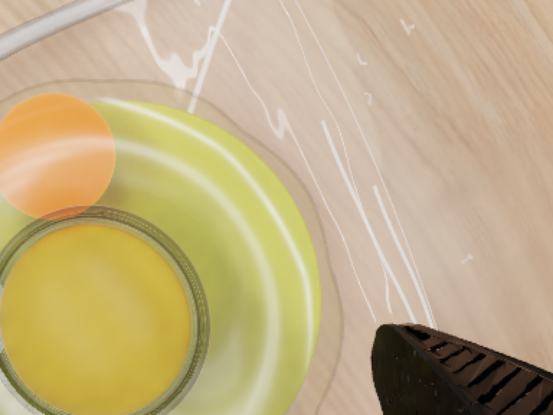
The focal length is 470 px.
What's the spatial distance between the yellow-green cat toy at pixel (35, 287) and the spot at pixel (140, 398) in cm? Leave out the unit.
2.4
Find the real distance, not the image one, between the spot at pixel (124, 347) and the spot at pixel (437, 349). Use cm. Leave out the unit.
4.6
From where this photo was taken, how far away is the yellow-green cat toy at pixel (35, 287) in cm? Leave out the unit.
6.4
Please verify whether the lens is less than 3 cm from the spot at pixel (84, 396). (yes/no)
no
